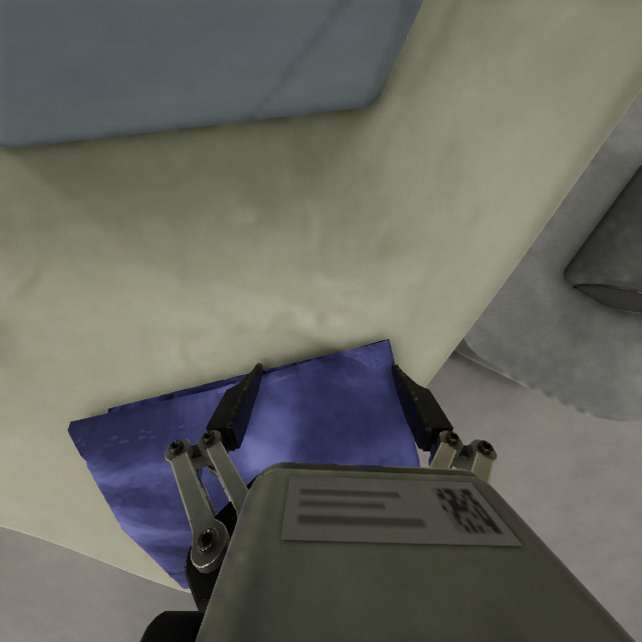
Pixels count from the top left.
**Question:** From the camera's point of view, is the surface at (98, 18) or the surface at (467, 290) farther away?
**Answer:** The more distant is the surface at (467, 290).

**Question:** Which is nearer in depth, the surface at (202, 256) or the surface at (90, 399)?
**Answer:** The surface at (202, 256) is the nearer one.

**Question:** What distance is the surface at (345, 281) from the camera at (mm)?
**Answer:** Its depth is about 157 millimetres.

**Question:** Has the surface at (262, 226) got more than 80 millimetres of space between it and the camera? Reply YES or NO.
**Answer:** YES

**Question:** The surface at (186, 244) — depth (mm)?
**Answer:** The camera is 152 millimetres from the surface at (186, 244).

